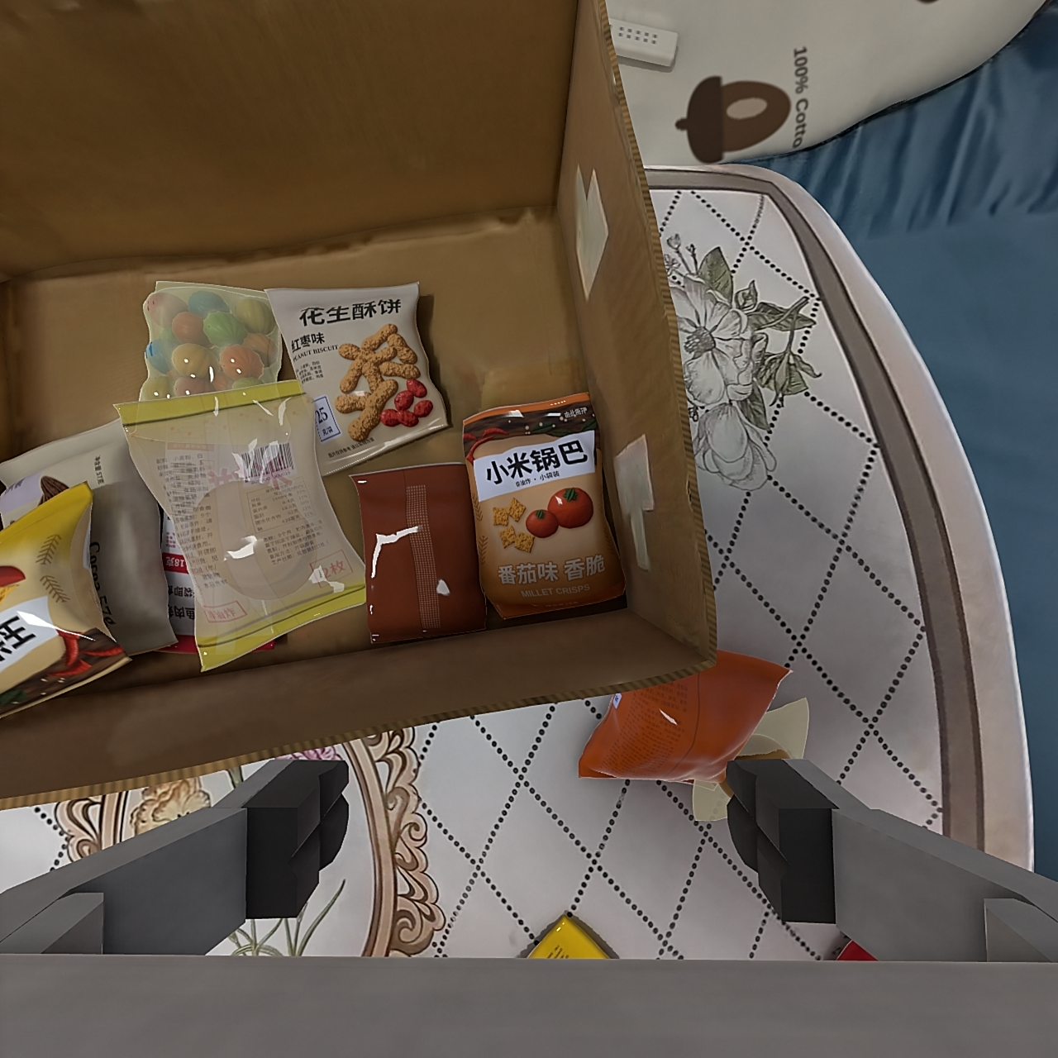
Find the true width of the orange snack bag at (507, 460). Roughly is fine.
Answer: 7 cm
The orange snack bag at (507, 460) length? Roughly is fine.
Answer: 11 cm
